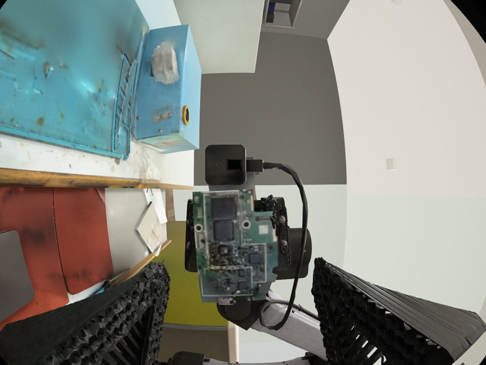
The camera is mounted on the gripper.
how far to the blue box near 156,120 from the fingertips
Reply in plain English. Straight-line range from the fingertips to the blue box near 156,120: 11.2 in.
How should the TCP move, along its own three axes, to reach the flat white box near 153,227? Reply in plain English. The fingertips will meet the flat white box near 153,227 after a gripper-frame move of 8.3 in to the left, 7.2 in down and 13.4 in forward.
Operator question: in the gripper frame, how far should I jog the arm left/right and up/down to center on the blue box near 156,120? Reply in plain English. In the tool frame, pointing the fingers straight at the blue box near 156,120 calls for a shift of 5.1 in to the left and 2.7 in up.
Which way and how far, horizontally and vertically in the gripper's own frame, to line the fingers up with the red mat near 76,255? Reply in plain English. The sideways and vertical offset from the gripper's axis to the red mat near 76,255 is 8.6 in to the left and 3.4 in down.
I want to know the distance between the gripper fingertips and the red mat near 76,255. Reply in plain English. Measured at the fingertips, my distance to the red mat near 76,255 is 9.9 in.
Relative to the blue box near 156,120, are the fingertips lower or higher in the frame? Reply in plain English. In the frame, the fingertips appear lower than the blue box near 156,120.
